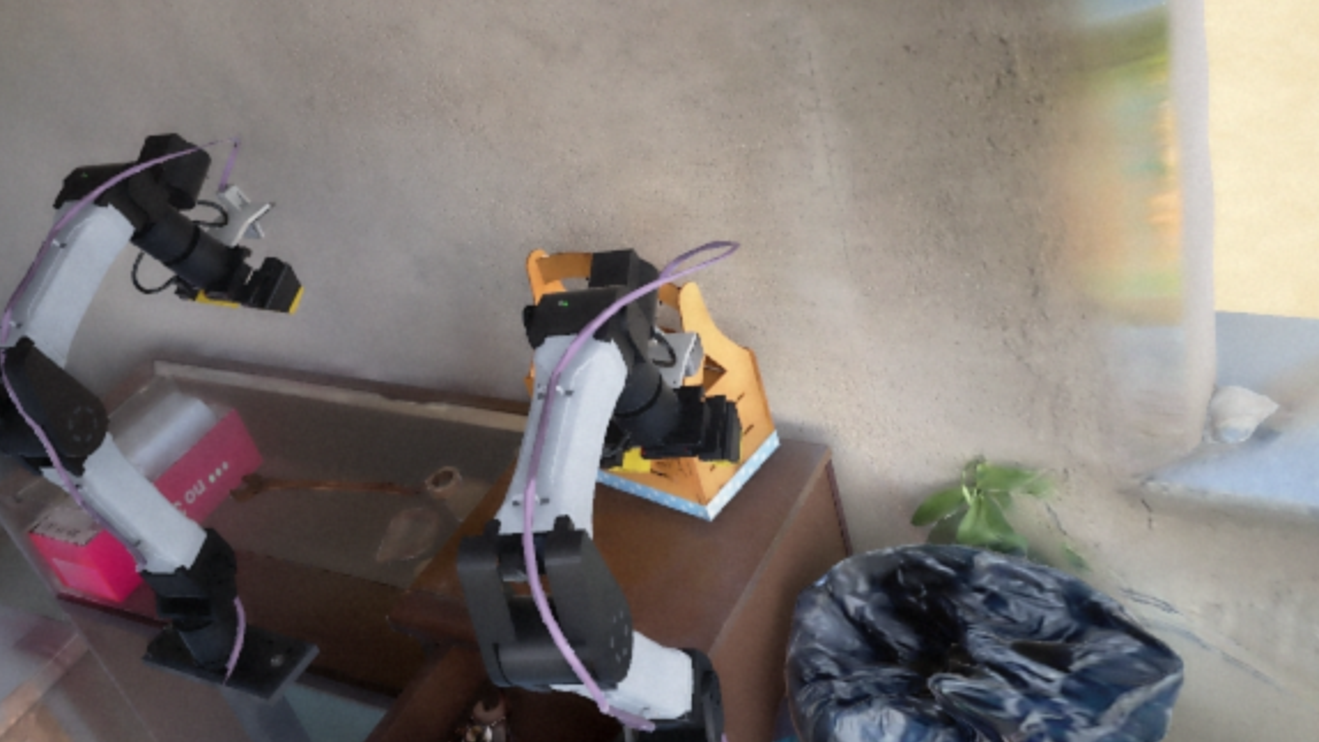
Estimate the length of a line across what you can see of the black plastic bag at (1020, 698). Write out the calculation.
True size ≈ 39.2 cm
Endpoints: (784, 698), (1178, 698)
Size in the image = 1178 − 784 = 394 px
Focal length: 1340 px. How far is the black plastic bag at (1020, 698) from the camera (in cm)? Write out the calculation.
Depth = focal length × true size / size in the image = 1340 × 39.2 / 394 = 133.3 cm
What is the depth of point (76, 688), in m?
2.31
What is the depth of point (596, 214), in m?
1.60
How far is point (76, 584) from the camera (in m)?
2.00
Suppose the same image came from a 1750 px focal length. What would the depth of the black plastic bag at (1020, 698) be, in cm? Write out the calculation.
Depth = focal length × true size / size in the image = 1750 × 39.2 / 394 = 174.1 cm
